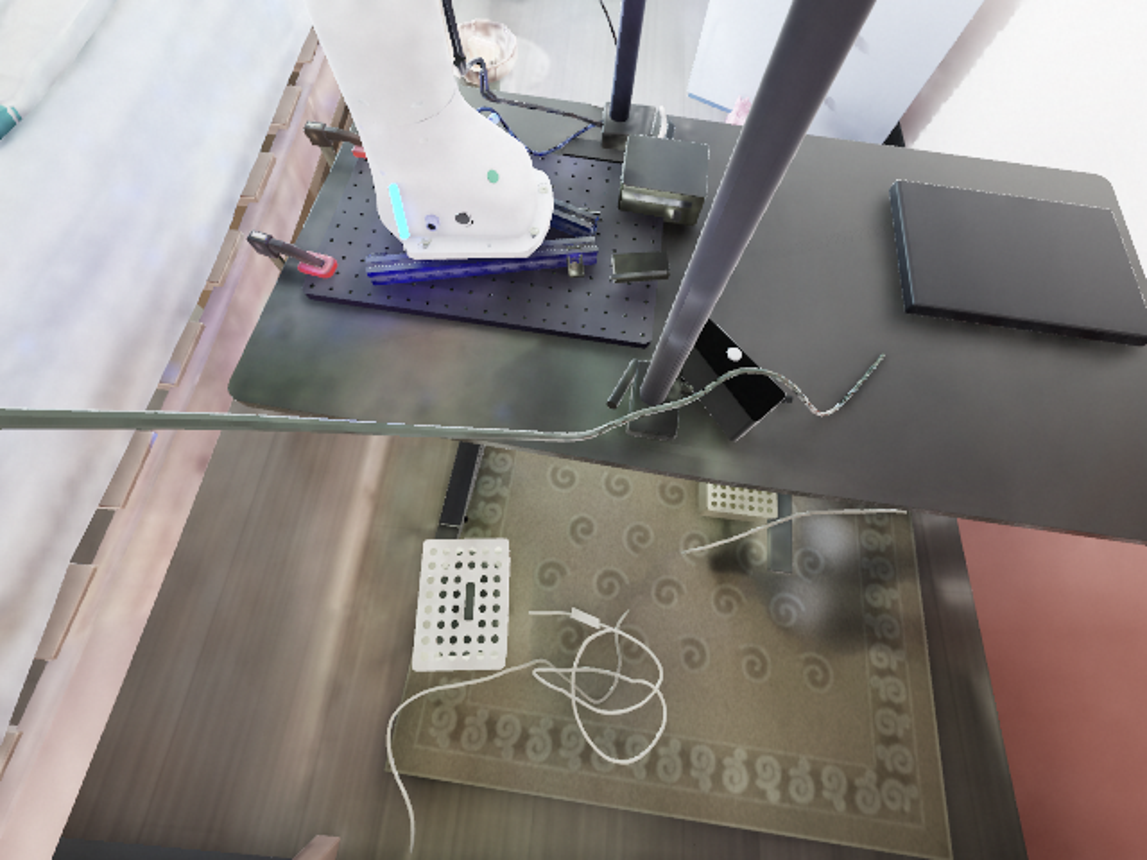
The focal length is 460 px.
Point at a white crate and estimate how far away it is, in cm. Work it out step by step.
Pixel: (459, 629)
Edges: (417, 604), (508, 607)
Span in pixels = sqrt((508 - 417)^2 + (607 - 604)^2) = 91 px
Real span ≈ 22.5 cm
Depth = focal length * real span / span in pixels = 460 * 22.5 / 91 = 113.7 cm
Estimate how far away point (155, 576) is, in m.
0.53
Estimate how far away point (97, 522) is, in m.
1.34
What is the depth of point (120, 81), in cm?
45.5
